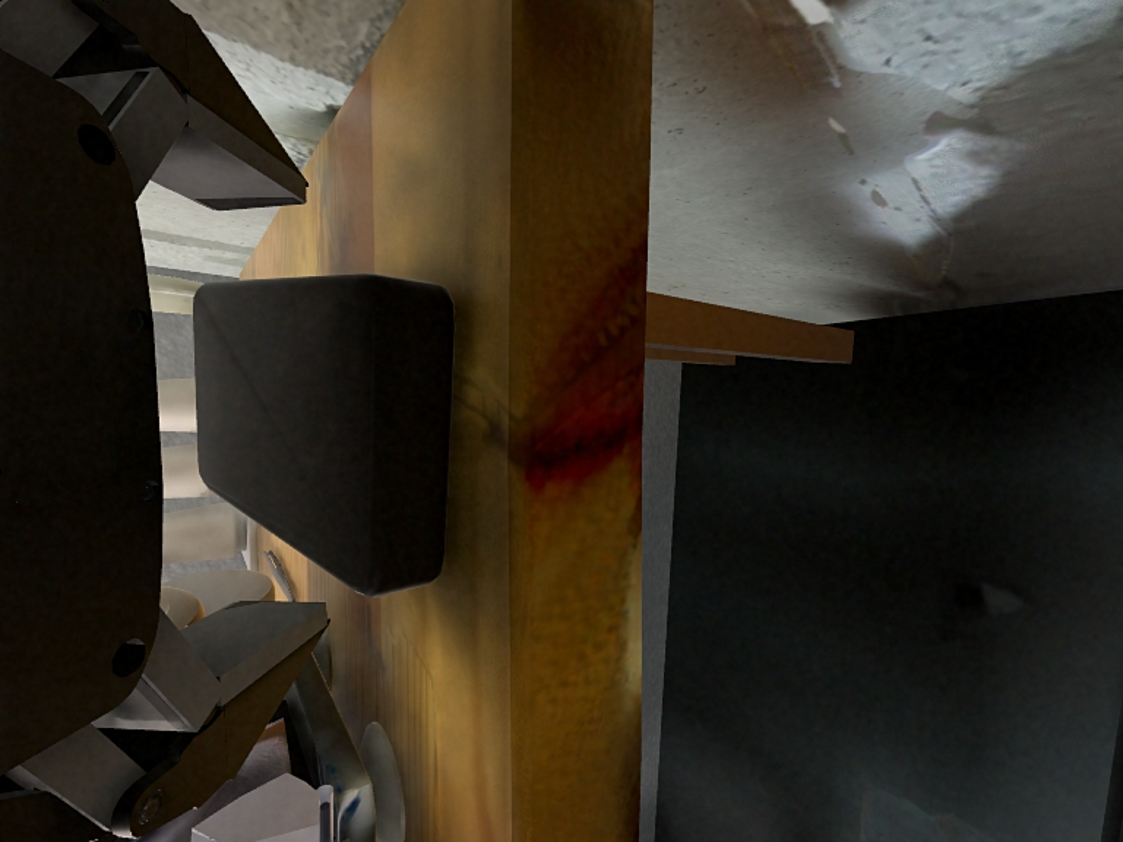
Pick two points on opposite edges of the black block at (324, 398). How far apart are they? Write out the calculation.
True span ≈ 7.9 cm
Edge pixels: (324, 276), (324, 569)
Apparent span = 569 − 276 = 293 px
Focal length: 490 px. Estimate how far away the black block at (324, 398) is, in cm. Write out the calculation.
Depth = focal length × true span / apparent span = 490 × 7.9 / 293 = 13.2 cm
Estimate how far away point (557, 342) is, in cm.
11.0
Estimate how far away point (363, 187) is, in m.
0.18
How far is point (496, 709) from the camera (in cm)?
11.6
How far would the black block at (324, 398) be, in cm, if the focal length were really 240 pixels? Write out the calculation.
Depth = focal length × true span / apparent span = 240 × 7.9 / 293 = 6.5 cm
